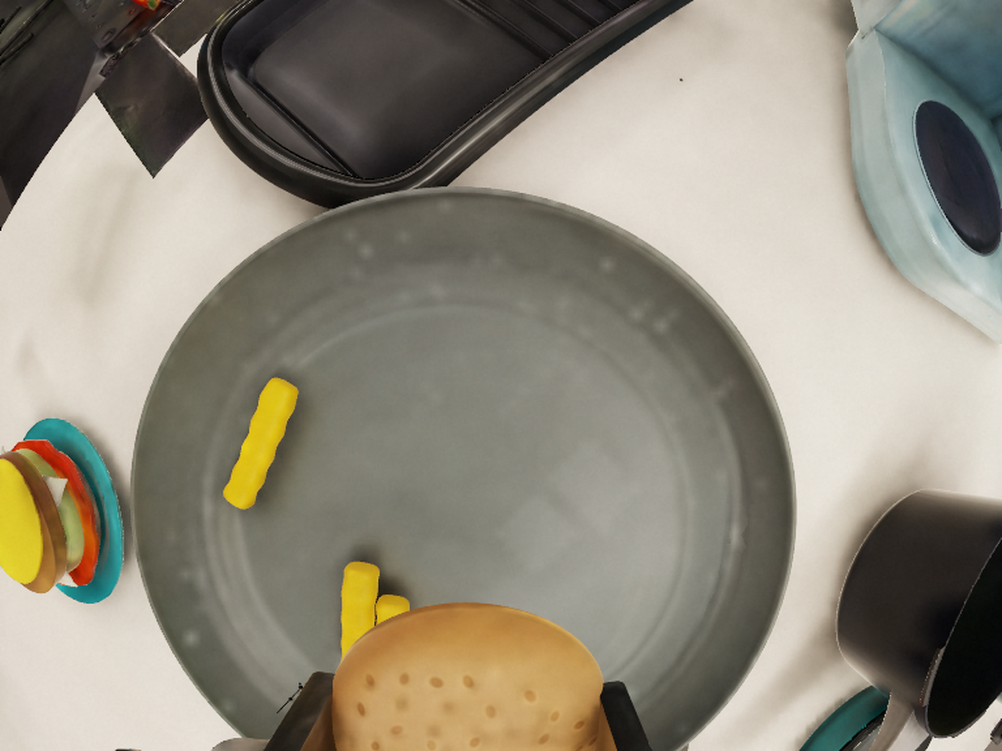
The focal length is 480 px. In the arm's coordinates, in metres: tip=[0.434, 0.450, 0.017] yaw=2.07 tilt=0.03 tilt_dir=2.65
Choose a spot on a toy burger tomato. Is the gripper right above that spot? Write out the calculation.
Toy burger tomato: at (81, 497)
Going straight down, the gripper lands at: (474, 589)
Error right in the picture: about -0.185 m
Error up in the picture: about 0.027 m
Picture right, in the arm's axes = (cos(yaw), sin(yaw)) = (cos(2.07), sin(2.07)) = (-0.479, 0.878)
Picture up, in the arm's axes = (-sin(yaw), cos(yaw)) = (-0.878, -0.479)
Move = error right * picture right + error up * picture up = -0.185 * (-0.479, 0.878) + 0.027 * (-0.878, -0.479) = (0.065, -0.175) m
New position = tip + move = (0.434, 0.450) + (0.065, -0.175) = (0.499, 0.275) m
Distance to move = sqrt(0.065^2 + (-0.175)^2) = 0.187 m
Lined up (within 0.02 m)? 0.187 >= 0.02, so no
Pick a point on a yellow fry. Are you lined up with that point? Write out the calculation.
Yellow fry: at (265, 430)
Going straight down, the gripper lands at: (474, 589)
Error right in the picture: about -0.077 m
Error up in the picture: about 0.062 m
Picture right, in the arm's axes = (cos(yaw), sin(yaw)) = (cos(2.07), sin(2.07)) = (-0.479, 0.878)
Picture up, in the arm's axes = (-sin(yaw), cos(yaw)) = (-0.878, -0.479)
Move = error right * picture right + error up * picture up = -0.077 * (-0.479, 0.878) + 0.062 * (-0.878, -0.479) = (-0.018, -0.097) m
New position = tip + move = (0.434, 0.450) + (-0.018, -0.097) = (0.416, 0.353) m
Distance to move = sqrt((-0.018)^2 + (-0.097)^2) = 0.099 m
Lined up (within 0.02 m)? 0.099 >= 0.02, so no
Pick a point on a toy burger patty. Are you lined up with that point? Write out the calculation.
Toy burger patty: at (51, 526)
Going straight down, the gripper lands at: (474, 589)
Error right in the picture: about -0.188 m
Error up in the picture: about 0.017 m
Picture right, in the arm's axes = (cos(yaw), sin(yaw)) = (cos(2.07), sin(2.07)) = (-0.479, 0.878)
Picture up, in the arm's axes = (-sin(yaw), cos(yaw)) = (-0.878, -0.479)
Move = error right * picture right + error up * picture up = -0.188 * (-0.479, 0.878) + 0.017 * (-0.878, -0.479) = (0.075, -0.173) m
New position = tip + move = (0.434, 0.450) + (0.075, -0.173) = (0.509, 0.277) m
Distance to move = sqrt(0.075^2 + (-0.173)^2) = 0.189 m
Lined up (within 0.02 m)? 0.189 >= 0.02, so no
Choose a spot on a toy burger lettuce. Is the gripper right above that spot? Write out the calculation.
Toy burger lettuce: at (67, 503)
Going straight down, the gripper lands at: (474, 589)
Error right in the picture: about -0.190 m
Error up in the picture: about 0.024 m
Picture right, in the arm's axes = (cos(yaw), sin(yaw)) = (cos(2.07), sin(2.07)) = (-0.479, 0.878)
Picture up, in the arm's axes = (-sin(yaw), cos(yaw)) = (-0.878, -0.479)
Move = error right * picture right + error up * picture up = -0.190 * (-0.479, 0.878) + 0.024 * (-0.878, -0.479) = (0.070, -0.178) m
New position = tip + move = (0.434, 0.450) + (0.070, -0.178) = (0.504, 0.272) m
Distance to move = sqrt(0.070^2 + (-0.178)^2) = 0.191 m
Lined up (within 0.02 m)? 0.191 >= 0.02, so no
